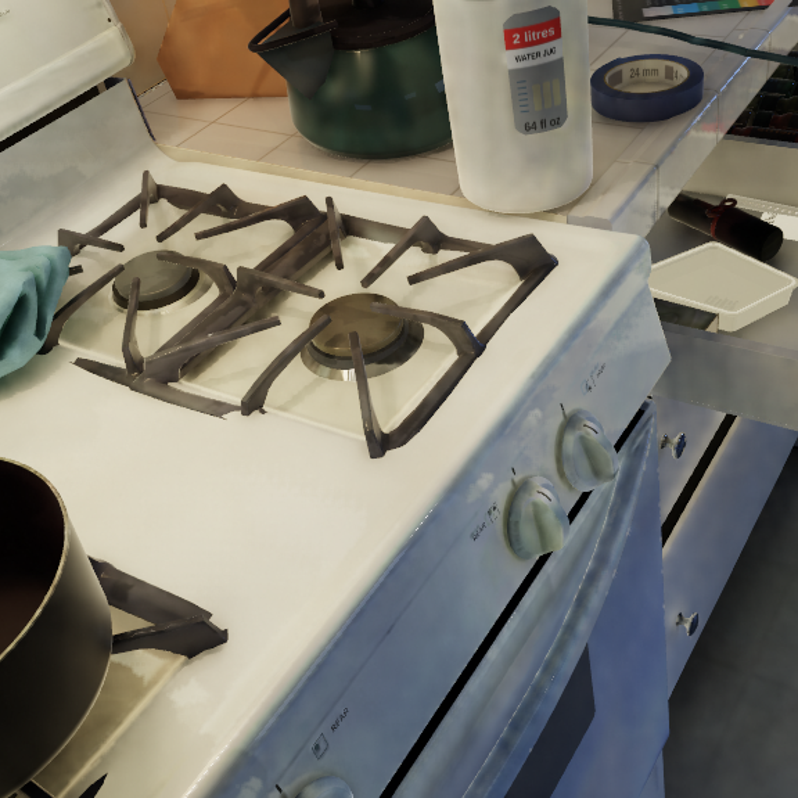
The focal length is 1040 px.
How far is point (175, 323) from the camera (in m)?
0.870
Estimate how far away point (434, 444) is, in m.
0.670
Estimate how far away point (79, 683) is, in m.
0.500
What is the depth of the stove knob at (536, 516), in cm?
69.9
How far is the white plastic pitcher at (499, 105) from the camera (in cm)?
83.8
